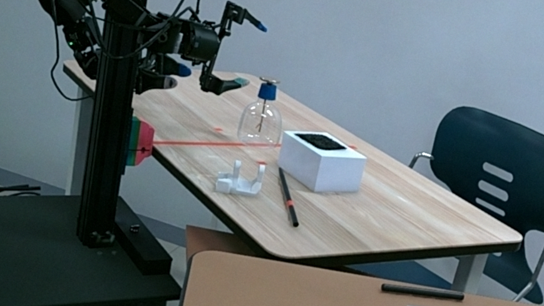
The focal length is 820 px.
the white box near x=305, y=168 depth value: 5 feet
